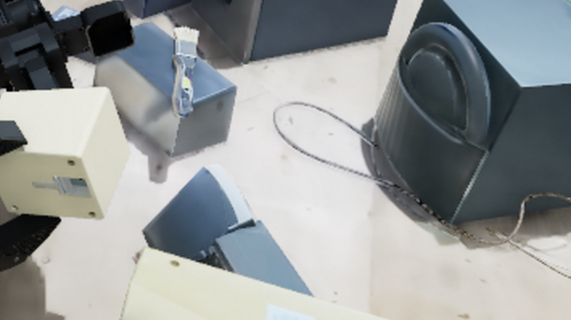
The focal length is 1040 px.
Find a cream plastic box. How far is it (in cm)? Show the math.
Position in the image: (36, 179)
Opposite edges: (52, 215), (62, 88)
Size in the image = sqrt((62 - 52)^2 + (215 - 88)^2) = 127 px
Actual size: about 11.2 cm
Depth = focal length * actual size / size in the image = 1040 * 11.2 / 127 = 91.7 cm
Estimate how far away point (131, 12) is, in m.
1.440
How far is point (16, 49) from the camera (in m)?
1.007
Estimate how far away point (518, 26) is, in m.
1.246
